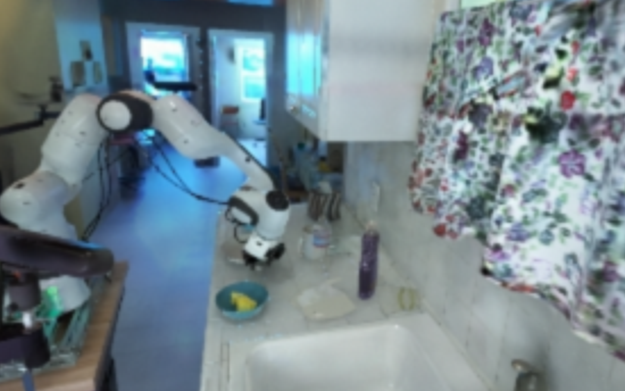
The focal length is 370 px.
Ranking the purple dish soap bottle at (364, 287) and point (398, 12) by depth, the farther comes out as the purple dish soap bottle at (364, 287).
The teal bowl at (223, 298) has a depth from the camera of 1127 mm.
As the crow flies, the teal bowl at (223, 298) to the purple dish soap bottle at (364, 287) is 410 mm.
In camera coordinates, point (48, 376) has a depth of 979 mm.
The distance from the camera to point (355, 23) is 946 mm.
